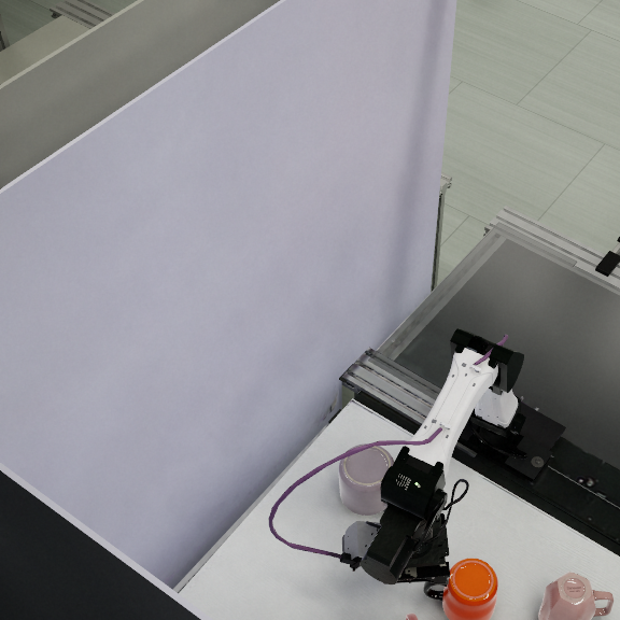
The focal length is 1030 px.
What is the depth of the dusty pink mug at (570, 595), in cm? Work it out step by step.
Physical size ≈ 10.7 cm
Opposite edges: (543, 595), (612, 595)
Apparent size = 612 - 543 = 69 px
Depth = focal length * physical size / apparent size = 1030 * 10.7 / 69 = 159.7 cm
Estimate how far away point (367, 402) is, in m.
1.96
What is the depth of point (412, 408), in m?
1.95
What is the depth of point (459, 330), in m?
1.48
